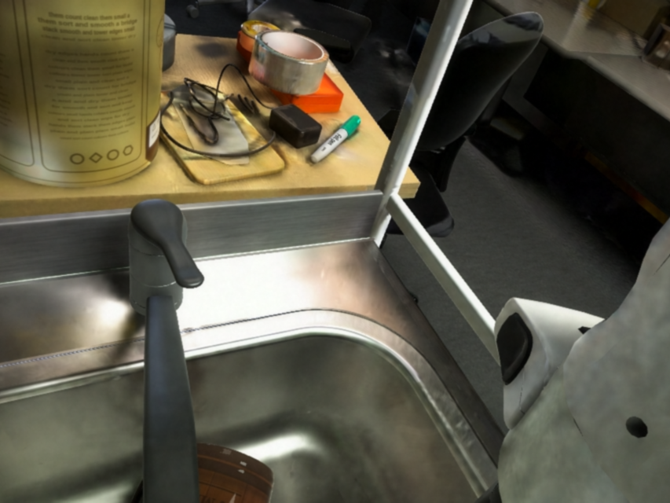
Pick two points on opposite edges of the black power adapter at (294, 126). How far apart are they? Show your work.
Real size ≈ 7.2 cm
Opposite edges: (272, 109), (316, 142)
Apparent size = √((316 − 272)² + (142 − 109)²) = 55 px
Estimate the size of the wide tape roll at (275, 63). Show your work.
Real size ≈ 10.2 cm
Opposite edges: (252, 51), (323, 73)
Apparent size = √((323 − 252)² + (73 − 51)²) = 74 px
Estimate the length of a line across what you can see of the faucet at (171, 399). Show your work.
Real size ≈ 2.5 cm
Opposite edges: (143, 399), (191, 399)
Apparent size = 191 − 143 = 48 px
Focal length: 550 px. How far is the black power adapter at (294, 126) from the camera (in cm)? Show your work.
Depth = focal length × real size ÷ apparent size = 550 × 7.2 ÷ 55 = 72.0 cm
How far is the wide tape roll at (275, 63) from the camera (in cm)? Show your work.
Depth = focal length × real size ÷ apparent size = 550 × 10.2 ÷ 74 = 75.8 cm
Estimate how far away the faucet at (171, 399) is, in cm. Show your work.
Depth = focal length × real size ÷ apparent size = 550 × 2.5 ÷ 48 = 28.6 cm
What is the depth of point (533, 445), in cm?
17.1
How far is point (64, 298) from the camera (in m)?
0.472
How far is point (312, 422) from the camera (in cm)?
58.9
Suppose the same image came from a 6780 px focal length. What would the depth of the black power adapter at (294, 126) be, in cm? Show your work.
Depth = focal length × real size ÷ apparent size = 6780 × 7.2 ÷ 55 = 887.6 cm
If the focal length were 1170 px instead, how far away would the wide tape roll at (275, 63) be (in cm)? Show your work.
Depth = focal length × real size ÷ apparent size = 1170 × 10.2 ÷ 74 = 161.3 cm
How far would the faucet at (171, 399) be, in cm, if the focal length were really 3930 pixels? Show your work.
Depth = focal length × real size ÷ apparent size = 3930 × 2.5 ÷ 48 = 204.7 cm
